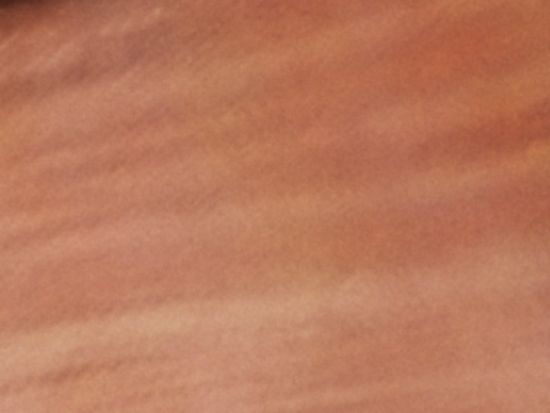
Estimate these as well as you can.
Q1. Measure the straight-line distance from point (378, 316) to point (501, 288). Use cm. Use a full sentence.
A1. Point (501, 288) lies at a distance from point (378, 316) of about 3.7 centimetres.

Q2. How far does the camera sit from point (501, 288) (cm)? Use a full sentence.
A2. The camera depth at point (501, 288) is 34.9 centimetres.

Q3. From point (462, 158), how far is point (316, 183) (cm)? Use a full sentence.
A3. The 3D distance between point (462, 158) and point (316, 183) comes to 4.5 centimetres.

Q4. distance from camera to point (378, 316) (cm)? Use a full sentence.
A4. The camera is separated from point (378, 316) by 34.6 centimetres.

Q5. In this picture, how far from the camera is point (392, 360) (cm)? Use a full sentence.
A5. Point (392, 360) is at a depth of 34.3 centimetres.

